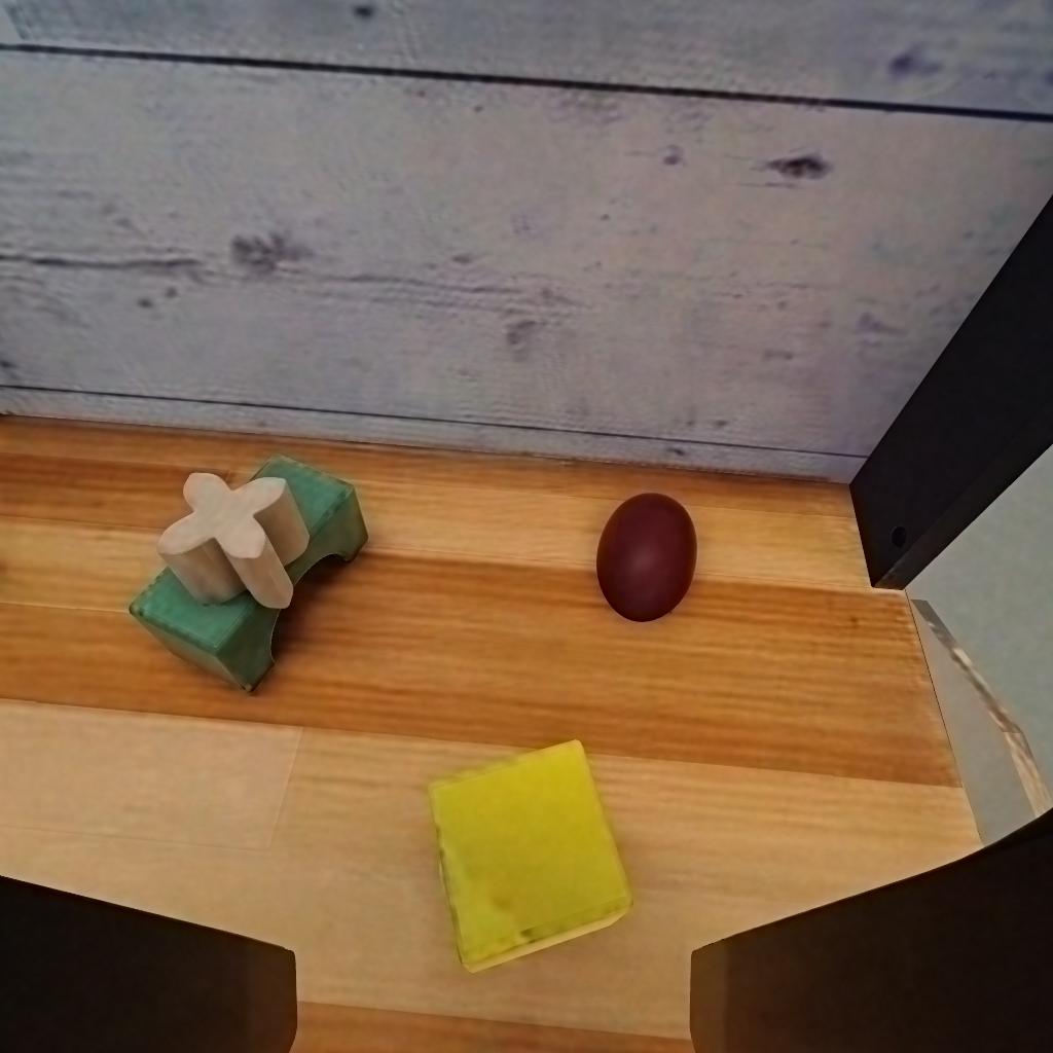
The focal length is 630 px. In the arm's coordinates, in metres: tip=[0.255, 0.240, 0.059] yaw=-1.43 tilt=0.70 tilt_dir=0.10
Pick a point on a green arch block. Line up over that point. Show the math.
Green arch block: pixel (233, 643)
Where the gripper would land: (497, 983)
Error right in the image ≈ -0.069 m
Error up in the image ≈ 0.071 m
Image right, in the arm's axes = (cos(yaw), sin(yaw)) = (cos(-1.43), sin(-1.43)) = (0.140, -0.990)
Image up, in the arm's axes = (-sin(yaw), cos(yaw)) = (0.990, 0.140)
Move = error right * image right + error up * image up = -0.069 * (0.140, -0.990) + 0.071 * (0.990, 0.140) = (0.061, 0.078) m
Target = tip + move = (0.255, 0.240) + (0.061, 0.078) = (0.316, 0.318) m
Length of the move = sqrt(0.061^2 + 0.078^2) = 0.099 m
Already lined up (within 0.02 m)? 0.099 >= 0.02, so no
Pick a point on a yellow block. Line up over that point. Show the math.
Yellow block: pixel (570, 881)
Where the gripper would land: (497, 983)
Error right in the image ≈ 0.012 m
Error up in the image ≈ 0.014 m
Image right, in the arm's axes = (cos(yaw), sin(yaw)) = (cos(-1.43), sin(-1.43)) = (0.140, -0.990)
Image up, in the arm's axes = (-sin(yaw), cos(yaw)) = (0.990, 0.140)
Move = error right * image right + error up * image up = 0.012 * (0.140, -0.990) + 0.014 * (0.990, 0.140) = (0.016, -0.010) m
Target = tip + move = (0.255, 0.240) + (0.016, -0.010) = (0.271, 0.230) m
Length of the move = sqrt(0.016^2 + (-0.010)^2) = 0.019 m
Already lined up (within 0.02 m)? 0.019 < 0.02, so yes
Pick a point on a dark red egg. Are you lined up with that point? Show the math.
Dark red egg: pixel (651, 577)
Where the gripper would land: (497, 983)
Error right in the image ≈ 0.046 m
Error up in the image ≈ 0.101 m
Image right, in the arm's axes = (cos(yaw), sin(yaw)) = (cos(-1.43), sin(-1.43)) = (0.140, -0.990)
Image up, in the arm's axes = (-sin(yaw), cos(yaw)) = (0.990, 0.140)
Move = error right * image right + error up * image up = 0.046 * (0.140, -0.990) + 0.101 * (0.990, 0.140) = (0.106, -0.031) m
Target = tip + move = (0.255, 0.240) + (0.106, -0.031) = (0.361, 0.209) m
Length of the move = sqrt(0.106^2 + (-0.031)^2) = 0.110 m
Lined up (within 0.02 m)? 0.110 >= 0.02, so no
